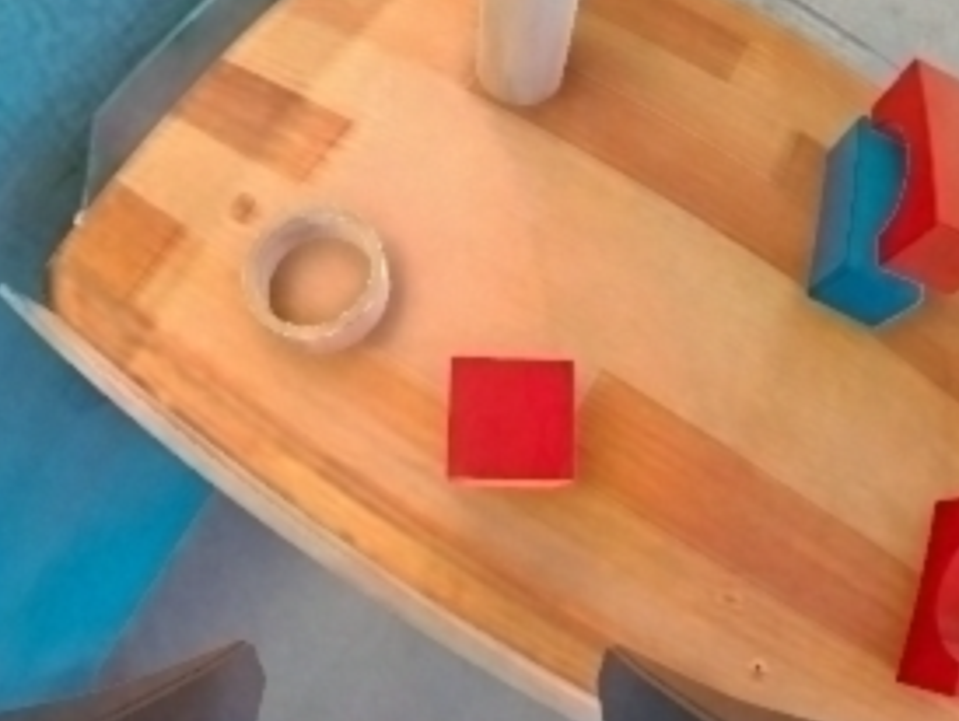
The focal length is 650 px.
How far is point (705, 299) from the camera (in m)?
0.184
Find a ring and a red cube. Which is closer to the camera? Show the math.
Ring: pixel (274, 243), depth ≈ 17.8 cm
Red cube: pixel (519, 442), depth ≈ 14.2 cm
Depths: 14.2 < 17.8
Closer to the camera: red cube
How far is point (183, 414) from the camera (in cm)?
17.6
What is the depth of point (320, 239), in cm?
19.0
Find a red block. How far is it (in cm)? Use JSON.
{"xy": [936, 229], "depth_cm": 12.9}
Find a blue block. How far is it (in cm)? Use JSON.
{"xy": [869, 187], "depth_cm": 16.3}
